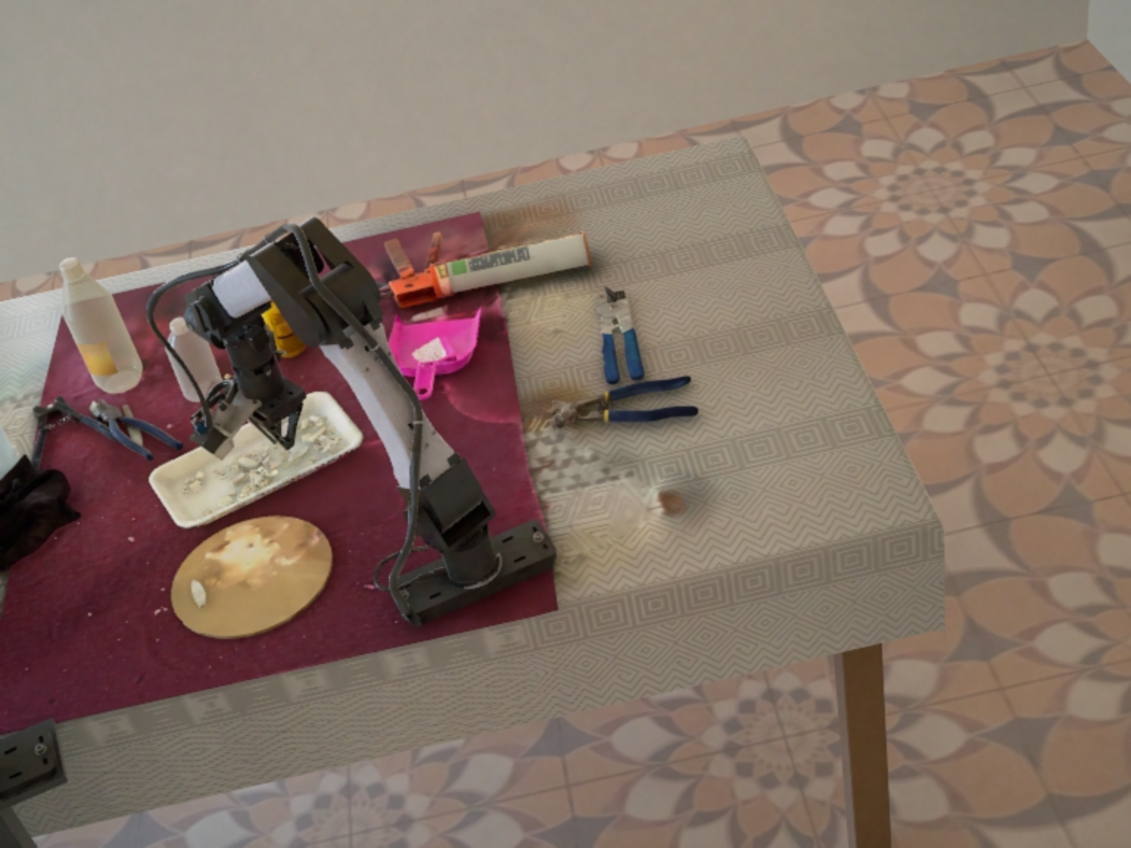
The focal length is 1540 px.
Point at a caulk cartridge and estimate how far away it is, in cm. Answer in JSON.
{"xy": [542, 259], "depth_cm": 230.0}
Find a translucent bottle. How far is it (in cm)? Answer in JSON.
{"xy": [121, 365], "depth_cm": 224.9}
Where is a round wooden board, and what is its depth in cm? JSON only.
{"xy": [265, 574], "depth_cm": 192.6}
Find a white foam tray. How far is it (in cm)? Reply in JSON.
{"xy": [178, 504], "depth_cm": 205.6}
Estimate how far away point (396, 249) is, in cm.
239.8
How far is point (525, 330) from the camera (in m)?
2.239
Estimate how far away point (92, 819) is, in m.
1.920
